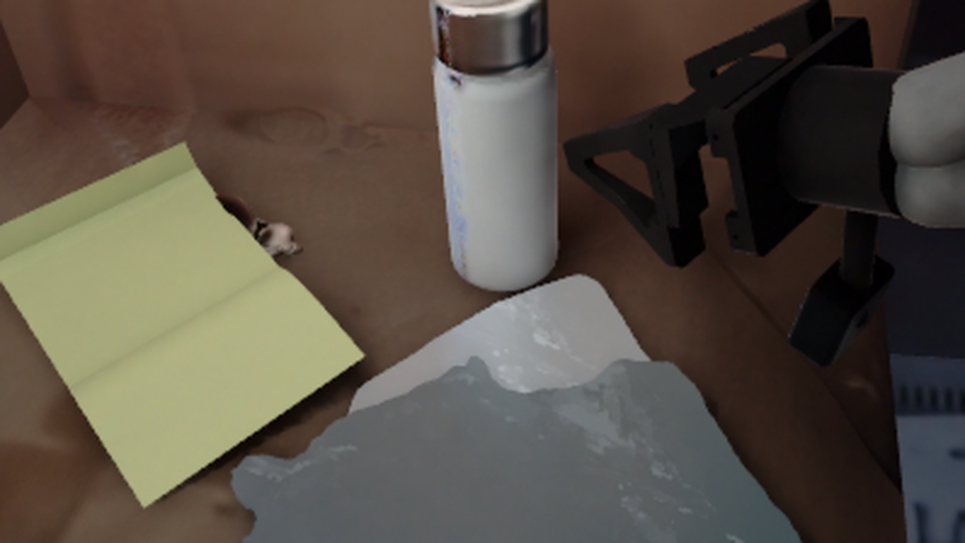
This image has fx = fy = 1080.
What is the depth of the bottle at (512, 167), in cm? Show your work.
Actual size ≈ 6.2 cm
Opposite edges: (444, 167), (557, 167)
Apparent size = 557 - 444 = 113 px
Distance from the camera = focal length × actual size / apparent size = 1080 × 6.2 / 113 = 59.3 cm
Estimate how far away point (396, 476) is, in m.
0.53
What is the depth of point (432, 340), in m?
0.60
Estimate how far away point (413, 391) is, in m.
0.57
